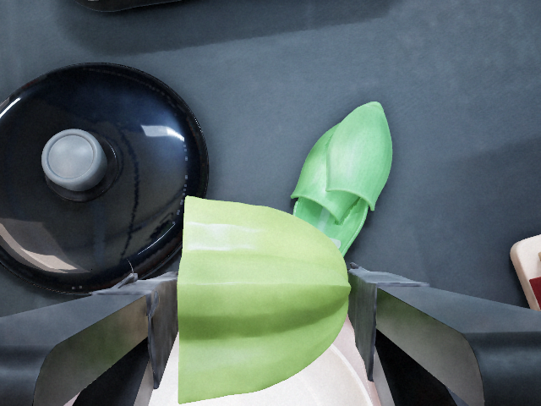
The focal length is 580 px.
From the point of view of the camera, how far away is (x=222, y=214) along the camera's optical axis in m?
0.135

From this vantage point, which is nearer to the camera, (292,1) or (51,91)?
(51,91)

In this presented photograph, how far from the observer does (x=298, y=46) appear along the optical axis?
29.5 cm

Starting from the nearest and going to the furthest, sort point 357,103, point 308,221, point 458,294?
point 458,294 → point 308,221 → point 357,103

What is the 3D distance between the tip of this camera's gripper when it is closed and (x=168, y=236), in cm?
11.6

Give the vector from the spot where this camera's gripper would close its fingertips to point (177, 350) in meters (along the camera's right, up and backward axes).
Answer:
(-0.038, -0.044, -0.096)

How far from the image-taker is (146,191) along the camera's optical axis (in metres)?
0.262

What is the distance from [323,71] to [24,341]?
23.4 cm

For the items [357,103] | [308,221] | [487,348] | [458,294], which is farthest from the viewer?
[357,103]

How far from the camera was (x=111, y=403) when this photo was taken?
11.8cm

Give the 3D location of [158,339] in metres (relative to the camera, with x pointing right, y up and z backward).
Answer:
(-0.026, -0.031, -0.132)

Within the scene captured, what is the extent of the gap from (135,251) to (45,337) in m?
0.173

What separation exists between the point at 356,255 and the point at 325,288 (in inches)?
5.74

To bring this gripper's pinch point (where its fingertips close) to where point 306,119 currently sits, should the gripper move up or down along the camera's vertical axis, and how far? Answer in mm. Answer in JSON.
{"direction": "up", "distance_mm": 61}

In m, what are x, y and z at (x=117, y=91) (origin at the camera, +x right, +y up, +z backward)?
(-0.073, 0.053, -0.275)

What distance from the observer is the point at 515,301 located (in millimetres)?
264

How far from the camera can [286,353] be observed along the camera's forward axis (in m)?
0.130

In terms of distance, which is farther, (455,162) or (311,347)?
(455,162)

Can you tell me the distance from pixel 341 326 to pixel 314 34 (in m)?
0.197

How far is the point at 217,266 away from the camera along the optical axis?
122 mm

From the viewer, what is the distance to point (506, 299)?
0.264 m

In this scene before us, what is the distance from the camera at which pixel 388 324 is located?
0.118 m

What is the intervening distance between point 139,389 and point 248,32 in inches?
8.56

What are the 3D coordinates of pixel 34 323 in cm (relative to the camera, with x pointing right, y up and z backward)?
(-3.9, -2.0, -9.6)

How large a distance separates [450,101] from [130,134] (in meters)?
0.157

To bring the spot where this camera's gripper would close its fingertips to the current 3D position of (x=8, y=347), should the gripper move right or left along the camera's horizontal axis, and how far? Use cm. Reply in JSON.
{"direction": "left", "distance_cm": 3.5}

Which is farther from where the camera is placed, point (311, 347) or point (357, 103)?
point (357, 103)
